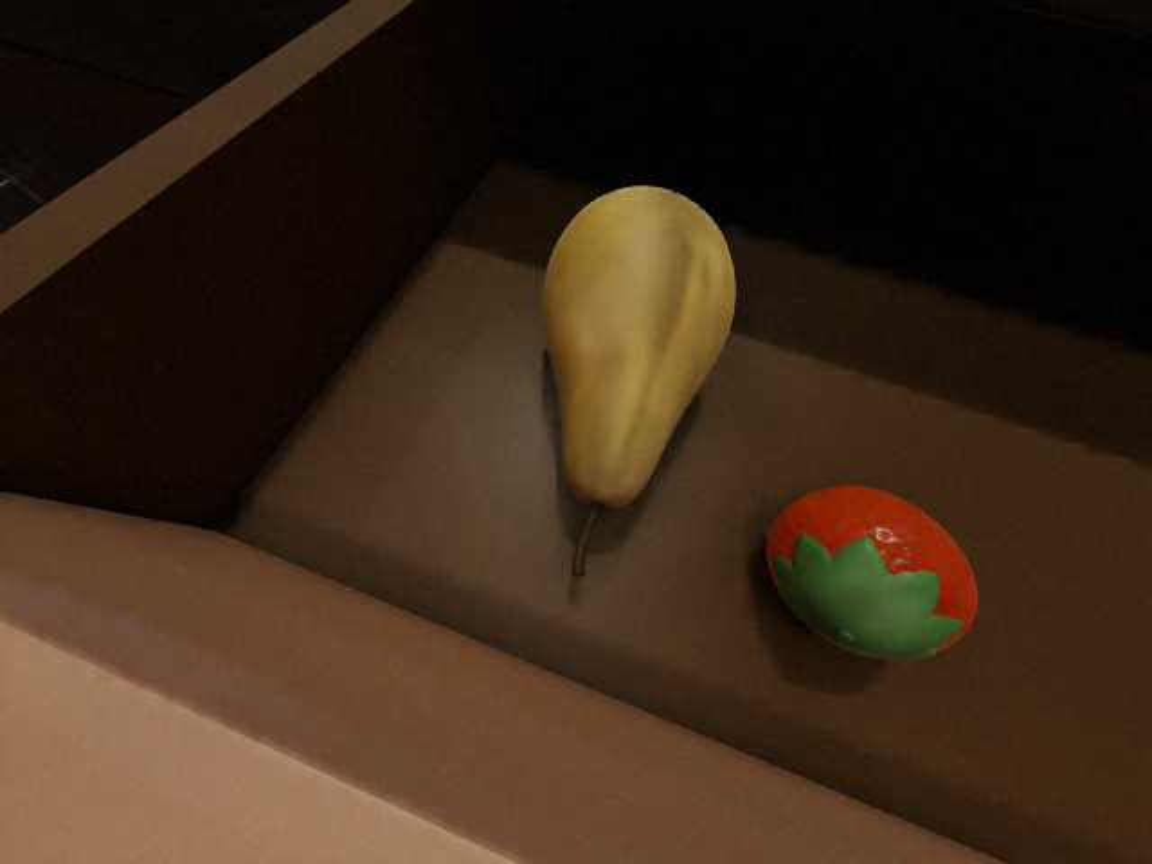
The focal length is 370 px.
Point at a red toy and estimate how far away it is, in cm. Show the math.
Location: (828, 549)
Edge pixels: (824, 638), (921, 509)
Span in the image = sqrt((921 - 824)^2 + (638 - 509)^2) = 161 px
Real span ≈ 4.0 cm
Depth = focal length * real span / span in the image = 370 * 4.0 / 161 = 9.2 cm
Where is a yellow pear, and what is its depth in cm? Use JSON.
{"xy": [663, 251], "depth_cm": 9.6}
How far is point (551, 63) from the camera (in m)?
0.22
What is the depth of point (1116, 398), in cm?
16.0
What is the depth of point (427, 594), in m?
0.11
